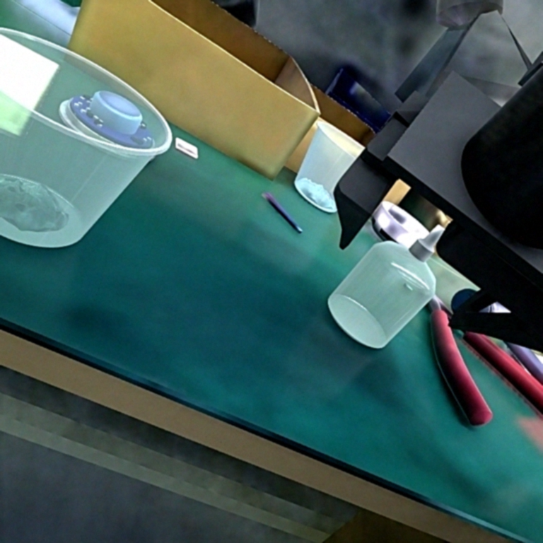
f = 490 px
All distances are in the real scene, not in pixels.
Input: The spot at pixel (172, 164) is how far from the spot at pixel (301, 228)? Reply in plain English.
Output: Just about 11.1 centimetres.
Input: The red handled pliers seen at (471, 404): less than 60 centimetres from camera? Return a boolean.
Output: True
Input: depth from camera for the small translucent bottle seen at (362, 297)
Reply in plain English.
Output: Depth: 27.8 centimetres.
Input: I wonder if the spot at pixel (242, 194) is further away from the camera than the spot at pixel (365, 109). Return a boolean.
Output: False
Input: Camera-to-spot at pixel (172, 164) range? Reply in plain English.
Output: Somewhere near 33.3 centimetres.
Input: Depth estimate for the small thin tapered strip seen at (276, 206), please. Reply in plain English.
Output: 37.8 centimetres, roughly.
Input: Estimate how far from the lens the spot at pixel (438, 354) is. Reply in plain English.
Output: Around 33.1 centimetres.
